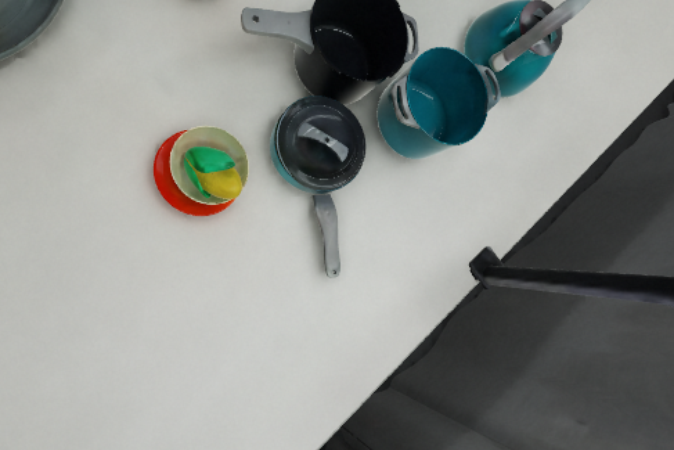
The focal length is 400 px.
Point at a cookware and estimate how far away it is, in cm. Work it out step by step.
Position in the image: (332, 133)
Endpoints: (319, 97), (319, 189)
Size in the image = 189 - 97 = 92 px
Physical size ≈ 10.8 cm
Distance from the camera = focal length × physical size / size in the image = 400 × 10.8 / 92 = 47.0 cm
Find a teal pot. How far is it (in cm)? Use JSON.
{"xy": [425, 119], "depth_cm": 55.0}
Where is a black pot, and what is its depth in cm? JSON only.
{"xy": [327, 39], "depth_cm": 50.8}
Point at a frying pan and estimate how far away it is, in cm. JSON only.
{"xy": [330, 212], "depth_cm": 48.2}
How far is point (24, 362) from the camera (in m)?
0.402
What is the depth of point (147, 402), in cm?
43.6
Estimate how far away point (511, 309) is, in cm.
124.6
